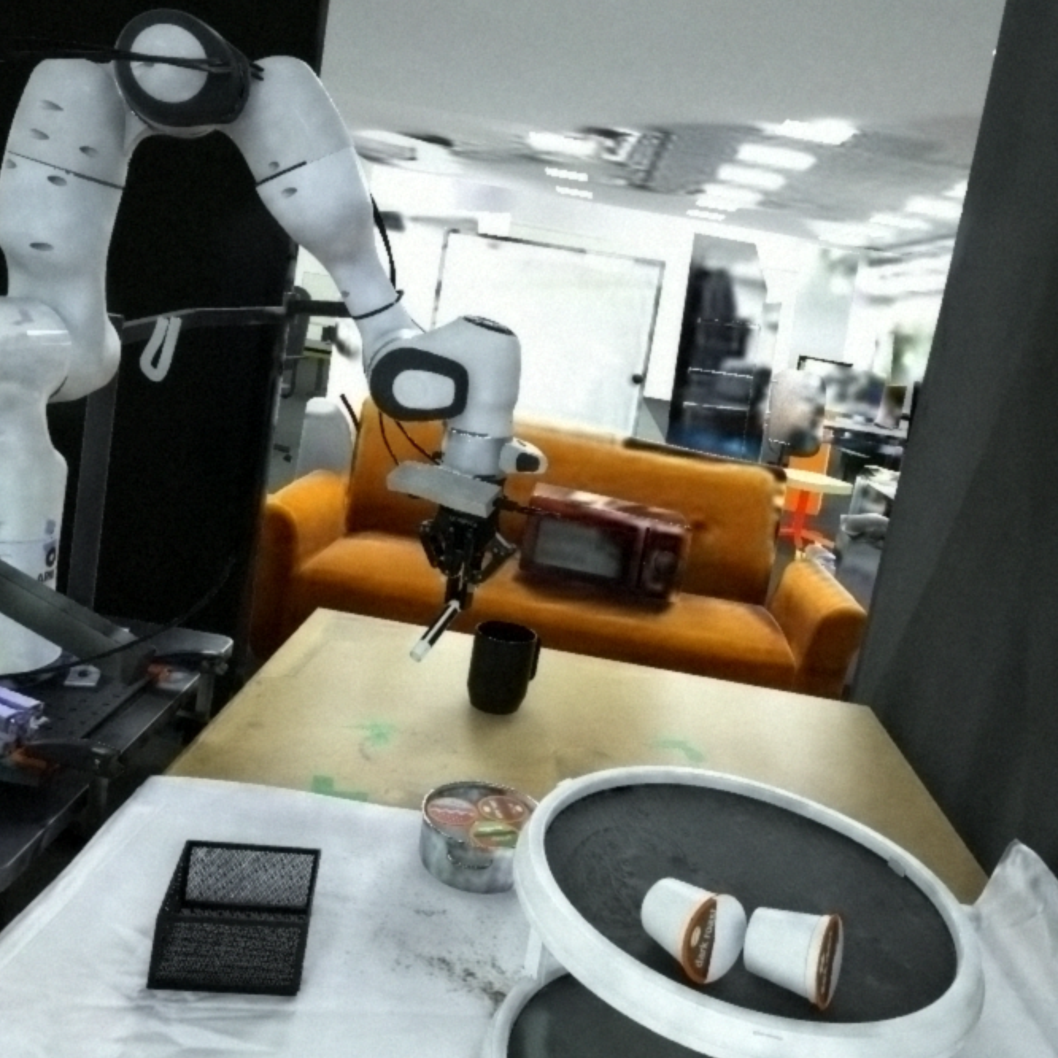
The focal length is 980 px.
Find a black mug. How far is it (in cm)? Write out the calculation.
Location: (496, 680)
Endpoints: (495, 714), (510, 623)
Size in pixels = √((510 − 495)² + (714 − 623)²) = 92 px
Real size ≈ 12.6 cm
Distance from the camera = focal length × real size ÷ size in pixels = 980 × 12.6 ÷ 92 = 134.2 cm
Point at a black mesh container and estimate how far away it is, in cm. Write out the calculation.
Location: (254, 988)
Endpoints: (158, 913), (309, 924)
Size in pixels = √((309 − 158)² + (924 − 913)²) = 151 px
Real size ≈ 10.8 cm
Distance from the camera = focal length × real size ÷ size in pixels = 980 × 10.8 ÷ 151 = 70.1 cm
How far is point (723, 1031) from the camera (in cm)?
51.5
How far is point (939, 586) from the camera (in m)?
1.423
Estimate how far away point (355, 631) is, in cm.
150.5
